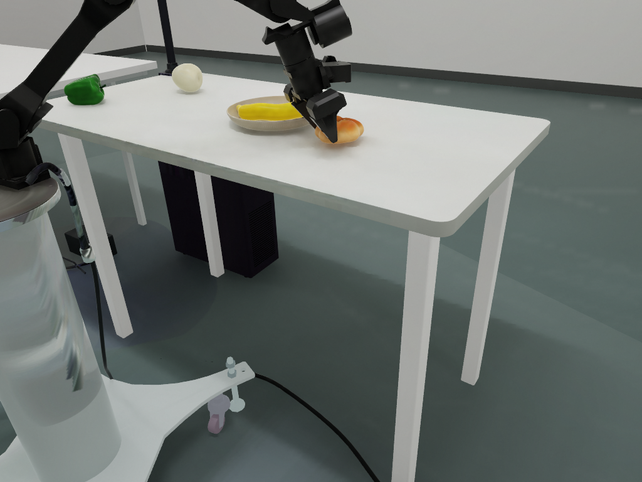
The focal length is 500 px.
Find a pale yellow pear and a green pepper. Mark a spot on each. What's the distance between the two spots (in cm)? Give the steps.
Pale yellow pear: at (190, 73), depth ≈ 133.5 cm
Green pepper: at (79, 92), depth ≈ 126.1 cm
Gap in the image plane ≈ 27.3 cm
Depth gap = 133.5 − 126.1 = 7.4 cm
Total distance = √(gap in the image plane² + depth gap²) = √(27.3² + 7.4²) = 28.3 cm
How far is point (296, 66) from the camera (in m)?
0.861
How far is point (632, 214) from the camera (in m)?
2.298
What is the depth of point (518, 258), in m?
1.991
